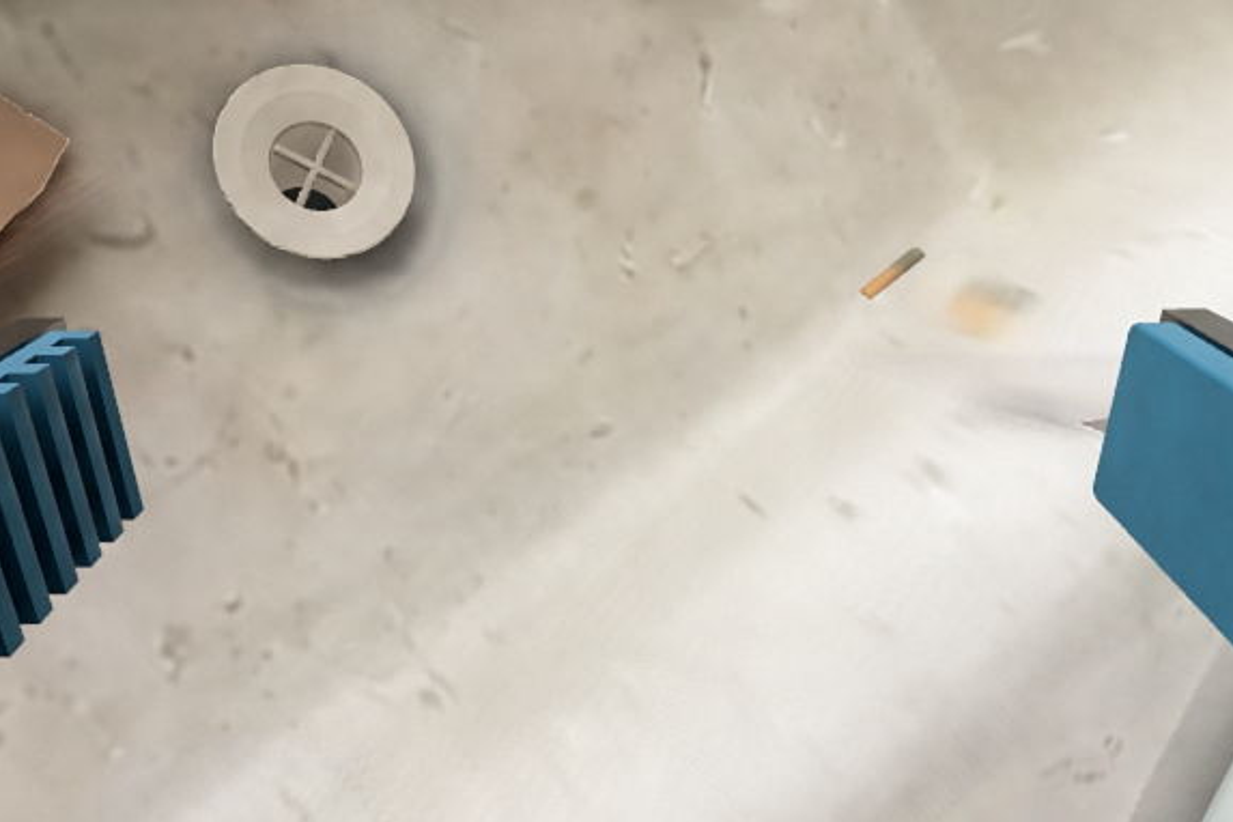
Can you estimate how wide the white drain fitting actually is? (Unit: centimeters) Answer: 5.1 centimeters
How far from the camera would you say the white drain fitting is? (Unit: centimeters) Answer: 27.1 centimeters
